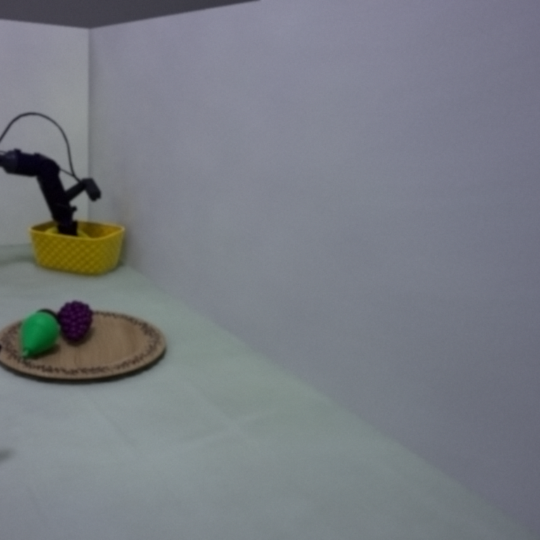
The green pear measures 0.063 m across.
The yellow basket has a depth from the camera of 1.508 m.
